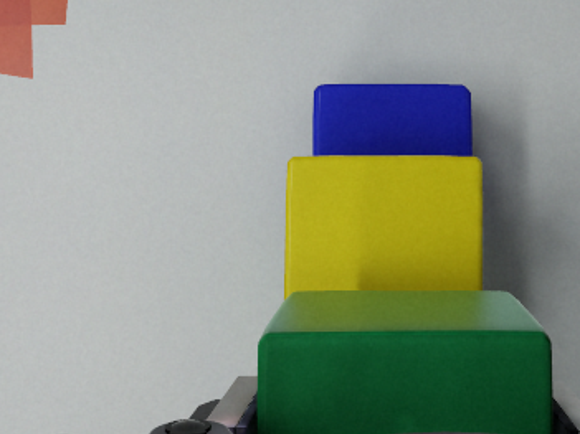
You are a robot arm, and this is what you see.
| measured depth of the spot at pixel (529, 254) | 324 mm |
| distance from the spot at pixel (529, 254) to the spot at pixel (169, 386) | 137 mm |
| true distance the spot at pixel (570, 147) to the spot at pixel (442, 363) | 190 mm |
| the spot at pixel (189, 408) or the spot at pixel (498, 332) farther away | the spot at pixel (189, 408) |
| estimated depth of the spot at pixel (570, 147) | 320 mm |
